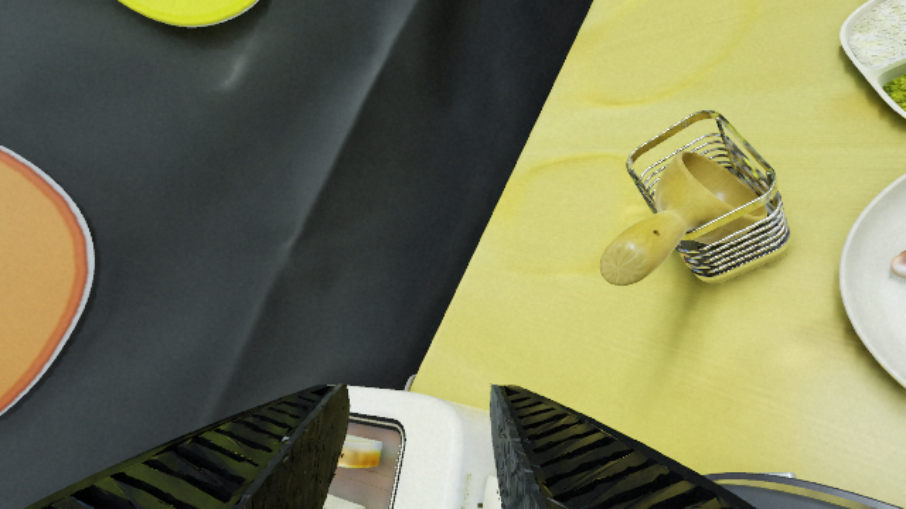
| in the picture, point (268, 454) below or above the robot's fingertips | below |
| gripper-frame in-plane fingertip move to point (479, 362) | right: 39 mm and down: 195 mm |
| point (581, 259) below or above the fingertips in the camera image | above |
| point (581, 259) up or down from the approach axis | down |
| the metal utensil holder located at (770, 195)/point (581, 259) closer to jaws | the metal utensil holder |
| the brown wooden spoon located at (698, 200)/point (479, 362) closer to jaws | the brown wooden spoon located at (698, 200) |
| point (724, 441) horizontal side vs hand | right |
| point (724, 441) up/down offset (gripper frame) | down: 162 mm |
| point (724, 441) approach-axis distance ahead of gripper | 188 mm |
